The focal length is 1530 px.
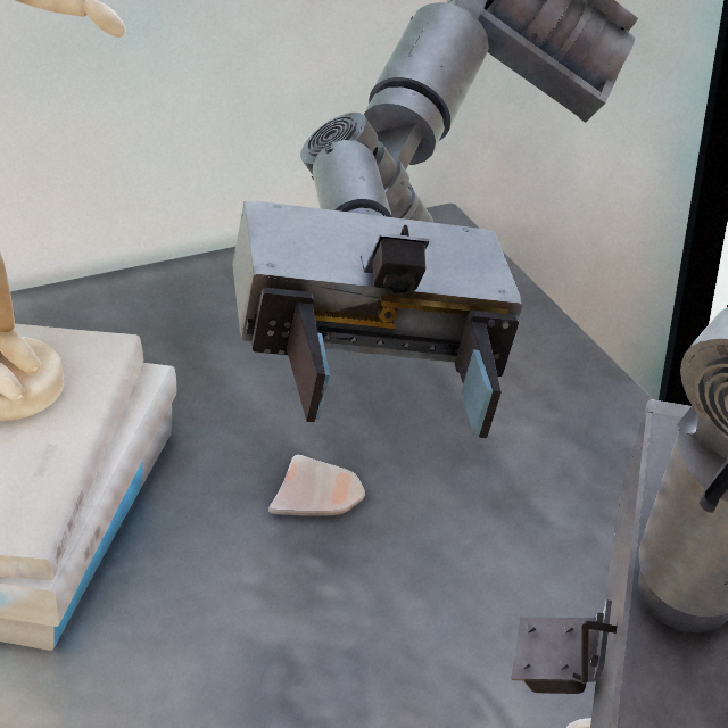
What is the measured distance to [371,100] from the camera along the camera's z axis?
42.40 inches

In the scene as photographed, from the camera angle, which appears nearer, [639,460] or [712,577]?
[712,577]

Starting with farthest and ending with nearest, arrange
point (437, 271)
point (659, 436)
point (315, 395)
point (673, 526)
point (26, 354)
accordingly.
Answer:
point (26, 354), point (437, 271), point (315, 395), point (659, 436), point (673, 526)

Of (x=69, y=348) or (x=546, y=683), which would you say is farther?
(x=69, y=348)

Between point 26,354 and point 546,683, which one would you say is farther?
point 26,354

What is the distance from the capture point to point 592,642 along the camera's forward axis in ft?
2.00

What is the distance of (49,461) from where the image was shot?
948 millimetres

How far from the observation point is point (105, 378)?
40.21 inches

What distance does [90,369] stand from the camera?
1.03m

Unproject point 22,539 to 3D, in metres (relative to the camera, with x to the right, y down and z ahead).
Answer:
(-0.198, 0.102, 0.888)

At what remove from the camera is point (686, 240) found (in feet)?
5.11

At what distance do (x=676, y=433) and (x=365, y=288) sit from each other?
285 mm

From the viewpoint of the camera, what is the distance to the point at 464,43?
3.616 feet

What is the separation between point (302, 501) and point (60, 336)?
20.3 centimetres

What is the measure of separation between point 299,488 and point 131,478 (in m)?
0.12

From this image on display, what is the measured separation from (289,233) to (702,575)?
0.42 m

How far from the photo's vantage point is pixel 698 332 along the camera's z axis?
1.62 metres

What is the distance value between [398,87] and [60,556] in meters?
0.41

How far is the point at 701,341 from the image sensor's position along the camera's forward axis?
16.89 inches

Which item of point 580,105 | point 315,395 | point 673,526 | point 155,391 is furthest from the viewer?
point 580,105

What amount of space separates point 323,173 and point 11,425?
10.03 inches

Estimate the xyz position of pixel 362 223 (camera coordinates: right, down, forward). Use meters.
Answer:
(-0.001, -0.082, 0.890)

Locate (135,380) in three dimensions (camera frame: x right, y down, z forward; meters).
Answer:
(-0.158, 0.011, 1.064)
